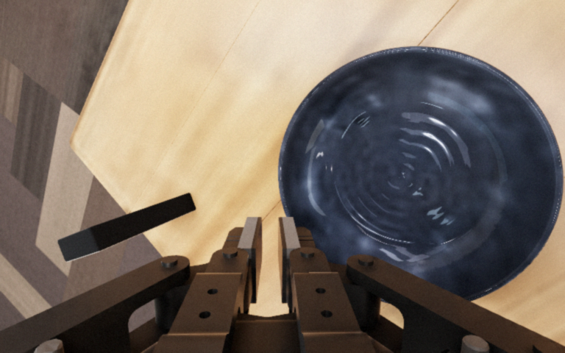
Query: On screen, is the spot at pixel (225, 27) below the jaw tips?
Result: No.
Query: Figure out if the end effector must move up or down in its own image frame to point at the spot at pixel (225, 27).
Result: up
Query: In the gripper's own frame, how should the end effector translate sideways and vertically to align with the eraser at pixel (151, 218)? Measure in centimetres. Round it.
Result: left: 13, down: 6
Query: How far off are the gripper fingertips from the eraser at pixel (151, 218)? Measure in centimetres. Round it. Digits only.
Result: 24
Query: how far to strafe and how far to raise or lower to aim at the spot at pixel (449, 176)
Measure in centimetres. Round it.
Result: right: 15, up: 0
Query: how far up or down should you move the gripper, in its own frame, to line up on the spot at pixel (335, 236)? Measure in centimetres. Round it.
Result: down: 6
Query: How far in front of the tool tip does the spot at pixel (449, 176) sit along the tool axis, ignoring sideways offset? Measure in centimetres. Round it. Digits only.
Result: 13
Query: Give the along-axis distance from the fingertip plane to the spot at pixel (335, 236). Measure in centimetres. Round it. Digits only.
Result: 15
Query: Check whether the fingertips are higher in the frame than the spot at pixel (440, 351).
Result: Yes.
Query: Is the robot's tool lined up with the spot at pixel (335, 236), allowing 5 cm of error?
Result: No.
